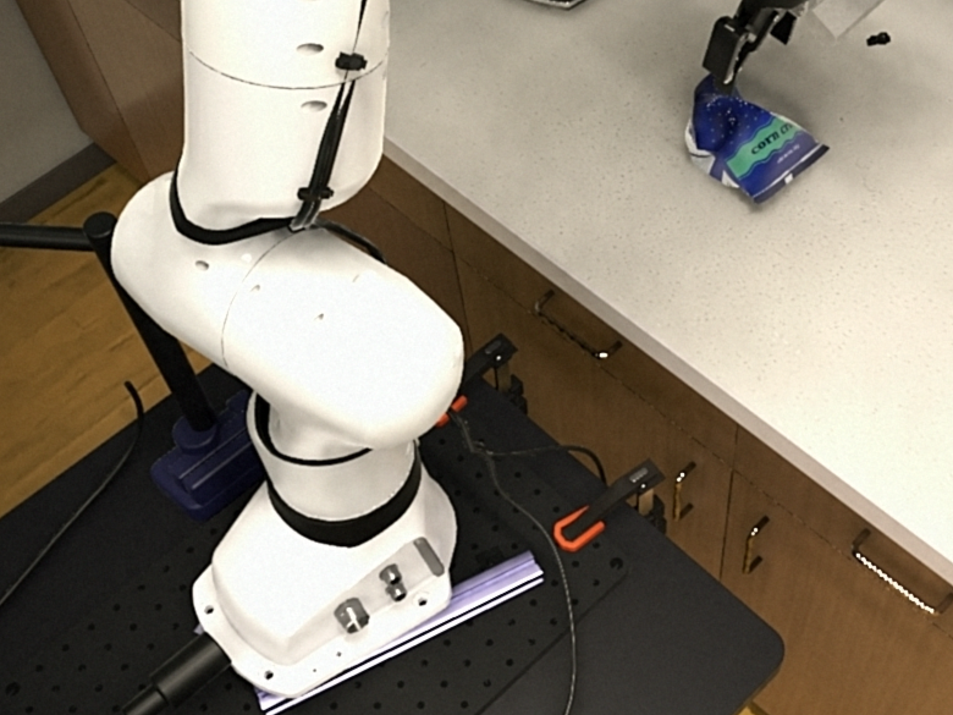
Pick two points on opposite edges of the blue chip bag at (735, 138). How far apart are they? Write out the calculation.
True size ≈ 12.6 cm
Opposite edges: (692, 112), (796, 176)
Apparent size = sqrt((796 - 692)^2 + (176 - 112)^2) = 122 px
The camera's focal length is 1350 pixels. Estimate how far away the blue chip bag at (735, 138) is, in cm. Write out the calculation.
Distance from the camera = focal length * true size / apparent size = 1350 * 12.6 / 122 = 139.4 cm
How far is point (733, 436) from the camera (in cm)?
139.5
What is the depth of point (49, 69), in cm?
237.4
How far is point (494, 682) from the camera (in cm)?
112.4
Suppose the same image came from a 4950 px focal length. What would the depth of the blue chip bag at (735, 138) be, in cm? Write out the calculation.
Distance from the camera = focal length * true size / apparent size = 4950 * 12.6 / 122 = 511.2 cm
